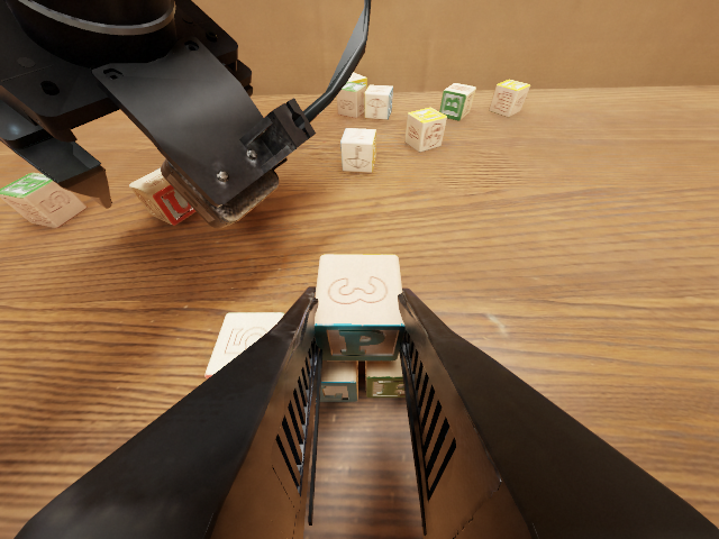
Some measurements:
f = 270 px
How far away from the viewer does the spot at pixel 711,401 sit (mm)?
~133 mm.

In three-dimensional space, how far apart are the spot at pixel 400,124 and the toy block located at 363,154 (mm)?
~124 mm.

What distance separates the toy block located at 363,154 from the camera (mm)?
~254 mm.

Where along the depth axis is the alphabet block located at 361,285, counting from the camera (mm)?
~92 mm.

